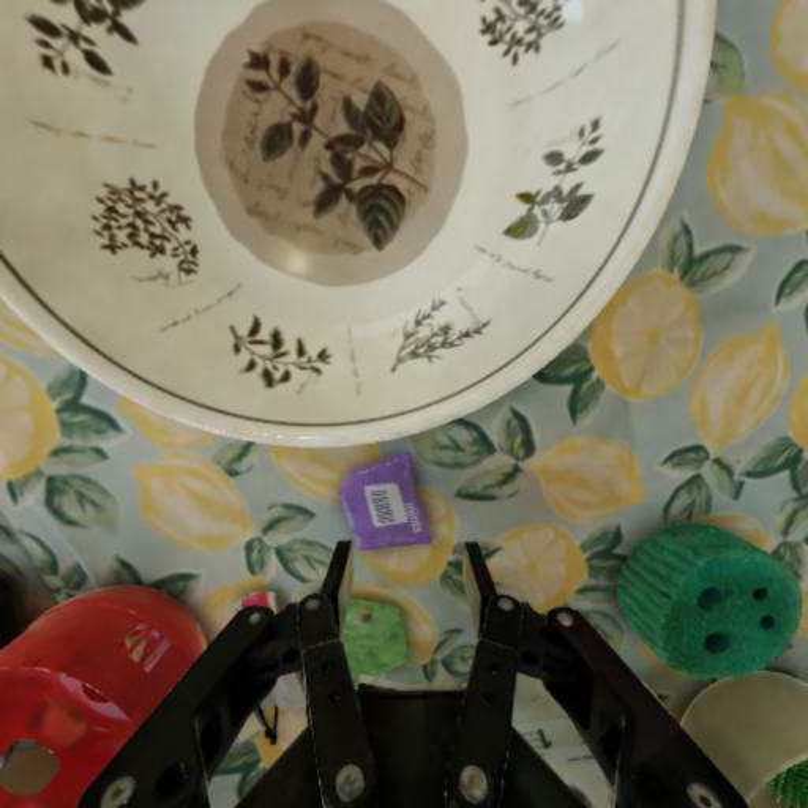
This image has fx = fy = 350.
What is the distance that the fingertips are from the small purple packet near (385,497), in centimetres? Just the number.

6.6

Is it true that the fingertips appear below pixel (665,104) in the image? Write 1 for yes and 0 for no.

1

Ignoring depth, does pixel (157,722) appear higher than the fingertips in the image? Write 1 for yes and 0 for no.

0

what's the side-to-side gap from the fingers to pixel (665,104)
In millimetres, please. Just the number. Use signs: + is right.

110

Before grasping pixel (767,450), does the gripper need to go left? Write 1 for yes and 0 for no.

0

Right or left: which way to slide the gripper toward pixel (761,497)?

right

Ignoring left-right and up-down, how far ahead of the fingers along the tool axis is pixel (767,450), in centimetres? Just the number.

7.8

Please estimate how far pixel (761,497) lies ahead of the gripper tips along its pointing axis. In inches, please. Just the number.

3.0

